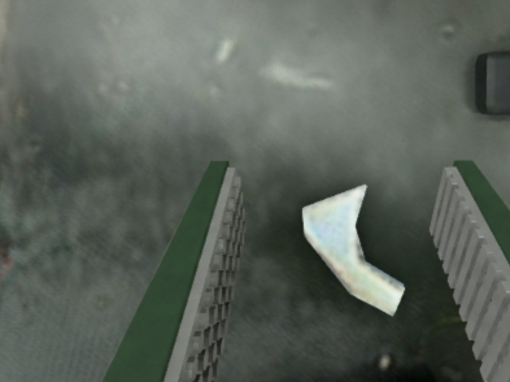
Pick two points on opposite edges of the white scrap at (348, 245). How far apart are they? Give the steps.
True size ≈ 4.4 cm
Opposite edges: (330, 197), (370, 303)
Apparent size = √((370 - 330)² + (303 - 197)²) = 113 px
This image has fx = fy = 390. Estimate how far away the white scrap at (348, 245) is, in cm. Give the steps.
Depth = focal length × true size / apparent size = 390 × 4.4 / 113 = 15.2 cm
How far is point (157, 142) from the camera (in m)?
0.146
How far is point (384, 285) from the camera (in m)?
0.146
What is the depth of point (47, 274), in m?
0.153
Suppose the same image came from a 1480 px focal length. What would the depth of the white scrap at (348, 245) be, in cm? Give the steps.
Depth = focal length × true size / apparent size = 1480 × 4.4 / 113 = 57.6 cm
